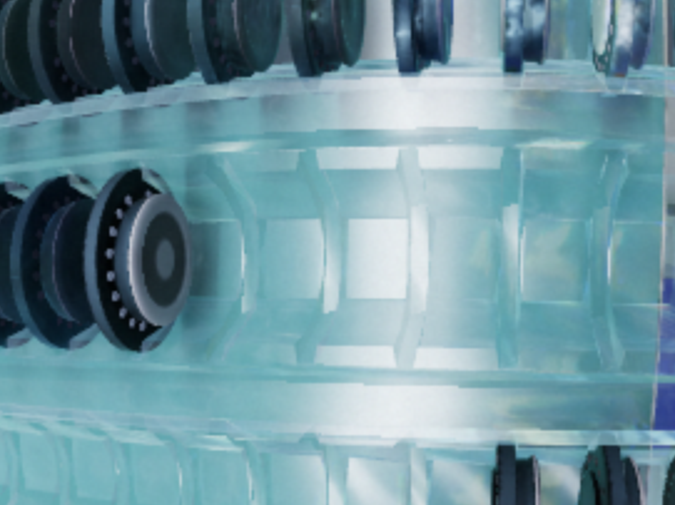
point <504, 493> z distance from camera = 111 mm.
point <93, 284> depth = 127 mm.
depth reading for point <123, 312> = 137 mm.
